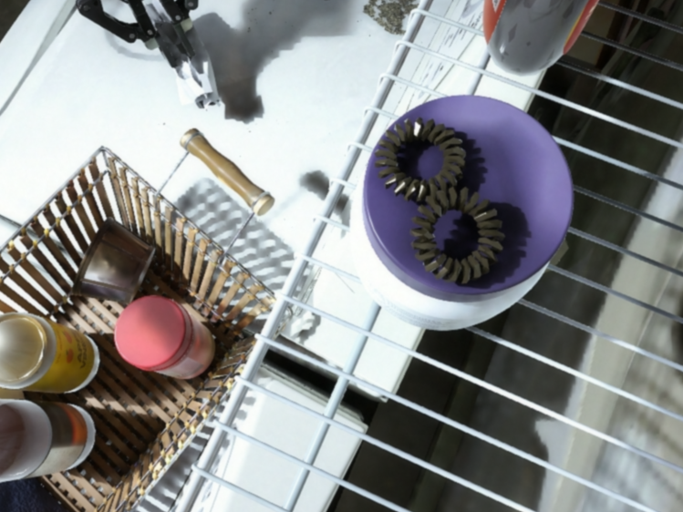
Question: Is the brown cup at (119, 281) less than 0.32 meters from the camera?
Answer: no

Question: Is the wicker basket at (204, 153) less than 0.3 meters from the camera?
Answer: no

Question: Is the spot at (403, 186) less than 0.3 meters from the camera?
Answer: yes

Question: Is the spot at (50, 381) less than 0.8 meters from the camera?
Answer: yes

